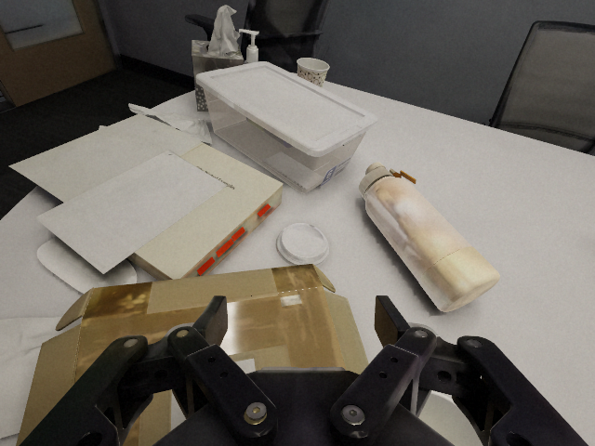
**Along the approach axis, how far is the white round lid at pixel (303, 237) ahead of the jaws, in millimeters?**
Around 272 millimeters forward.

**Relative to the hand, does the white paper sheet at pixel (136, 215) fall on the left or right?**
I'm going with left.

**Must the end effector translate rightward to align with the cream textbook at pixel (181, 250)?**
no

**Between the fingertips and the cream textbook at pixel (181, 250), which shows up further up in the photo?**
In the photo, the cream textbook at pixel (181, 250) appears further up.

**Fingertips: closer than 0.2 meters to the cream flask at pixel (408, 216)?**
no

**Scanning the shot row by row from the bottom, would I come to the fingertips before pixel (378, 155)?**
Yes.

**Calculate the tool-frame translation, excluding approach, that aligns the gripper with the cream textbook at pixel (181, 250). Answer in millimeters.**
Move 155 millimeters left and 23 millimeters down.

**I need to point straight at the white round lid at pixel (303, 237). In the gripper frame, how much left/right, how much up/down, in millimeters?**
It's 8 millimeters right and 24 millimeters down.

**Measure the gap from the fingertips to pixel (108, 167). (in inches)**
It measures 17.2 inches.

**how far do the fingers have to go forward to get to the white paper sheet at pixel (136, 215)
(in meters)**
0.228 meters from the fingertips.

